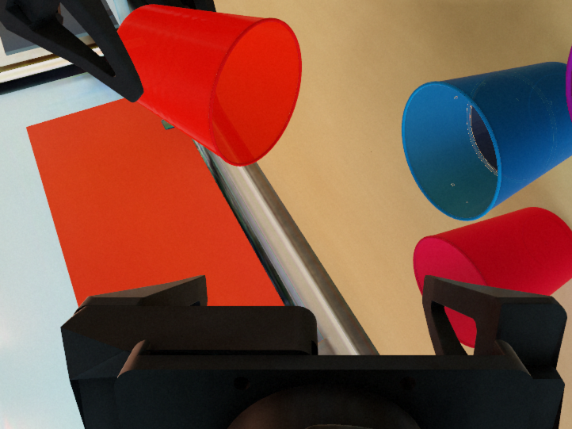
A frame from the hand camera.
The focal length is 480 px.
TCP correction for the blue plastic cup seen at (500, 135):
0.086 meters to the right, 0.065 meters up.
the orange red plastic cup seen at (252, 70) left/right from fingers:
0.036 meters to the left.
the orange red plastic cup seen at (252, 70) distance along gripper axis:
0.104 meters.
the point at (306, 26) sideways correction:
0.002 meters to the left.
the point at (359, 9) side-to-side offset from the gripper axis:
0.044 meters to the right.
